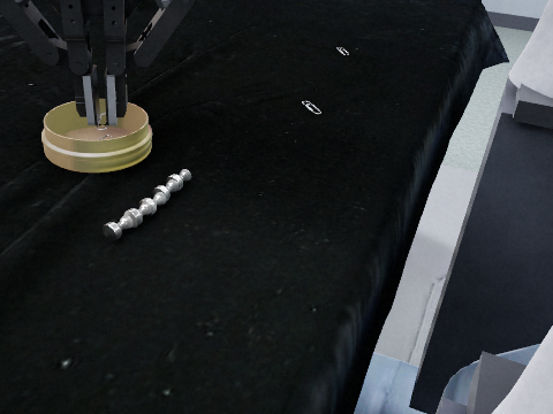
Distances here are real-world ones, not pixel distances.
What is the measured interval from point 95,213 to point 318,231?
135 millimetres

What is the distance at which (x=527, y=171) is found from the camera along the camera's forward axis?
1.867 feet

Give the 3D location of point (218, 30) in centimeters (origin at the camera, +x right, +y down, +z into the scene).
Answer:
(-6.8, -20.7, 69.4)

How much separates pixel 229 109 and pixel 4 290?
264mm

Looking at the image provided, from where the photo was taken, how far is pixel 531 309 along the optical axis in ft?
2.087

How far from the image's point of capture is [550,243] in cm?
59.4

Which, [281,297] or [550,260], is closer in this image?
[281,297]

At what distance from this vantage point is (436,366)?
2.358 ft

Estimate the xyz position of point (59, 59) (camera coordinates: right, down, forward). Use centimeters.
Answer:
(-14.1, -9.6, 38.1)

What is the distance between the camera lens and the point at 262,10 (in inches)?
30.89

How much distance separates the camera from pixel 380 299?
368mm

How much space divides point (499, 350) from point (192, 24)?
20.19 inches

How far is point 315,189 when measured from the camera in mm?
400

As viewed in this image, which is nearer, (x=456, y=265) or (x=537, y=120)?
(x=537, y=120)

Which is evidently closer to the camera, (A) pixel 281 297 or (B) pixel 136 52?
(A) pixel 281 297

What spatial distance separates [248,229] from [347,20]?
50.7cm

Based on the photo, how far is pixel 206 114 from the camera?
489 mm

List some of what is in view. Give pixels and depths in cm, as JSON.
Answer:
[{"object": "knobbly rod", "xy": [108, 230], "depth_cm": 32.9}]
